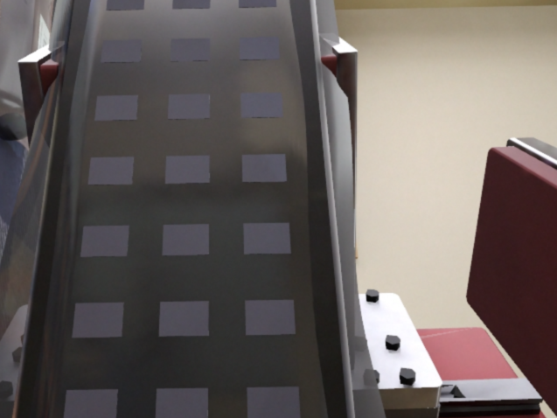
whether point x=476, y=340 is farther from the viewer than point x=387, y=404 yes
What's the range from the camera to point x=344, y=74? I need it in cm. 10.4 centimeters
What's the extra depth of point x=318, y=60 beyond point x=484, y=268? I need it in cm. 2.3 centimeters
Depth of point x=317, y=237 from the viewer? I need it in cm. 8.7 centimeters
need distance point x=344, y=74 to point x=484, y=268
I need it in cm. 4.4 centimeters
